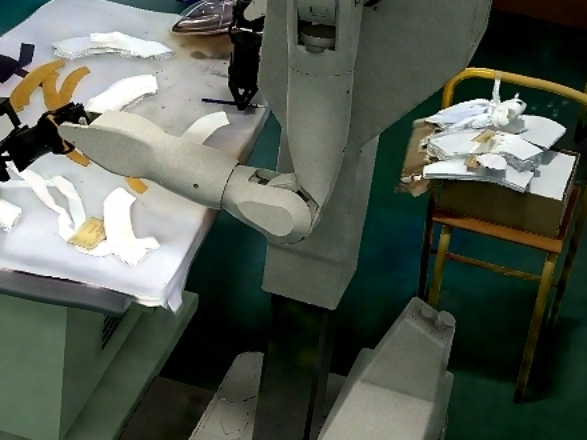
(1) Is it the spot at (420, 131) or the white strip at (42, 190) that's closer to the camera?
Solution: Checking the spot at (420, 131) against the white strip at (42, 190), the one with less depth is the white strip at (42, 190).
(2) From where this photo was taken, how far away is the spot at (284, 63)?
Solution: The spot at (284, 63) sits 3.57 meters from the camera.
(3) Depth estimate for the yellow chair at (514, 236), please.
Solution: The depth of the yellow chair at (514, 236) is 4.53 meters.
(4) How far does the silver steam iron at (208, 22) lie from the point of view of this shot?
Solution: In this image, the depth of the silver steam iron at (208, 22) is roughly 4.44 meters.
